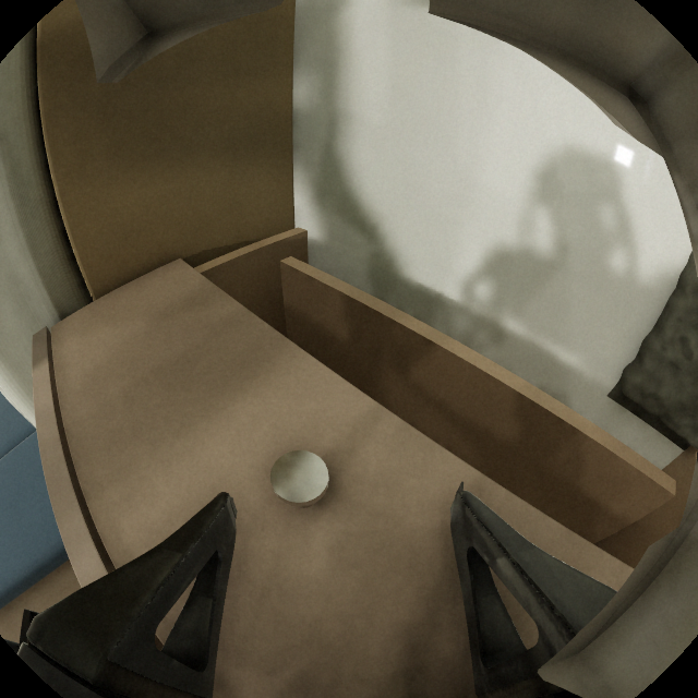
[request] In the robot's wrist image, does the tool tip move up or down to aim at the point at (347, 538)?
[reply] Down.
[request] The point at (465, 397) within 40cm of the fingers' ends? Answer yes or no.
[reply] Yes.
[request] Determine the left-right offset of the point at (641, 417) from the fingertips.
[reply] 27.0cm right.
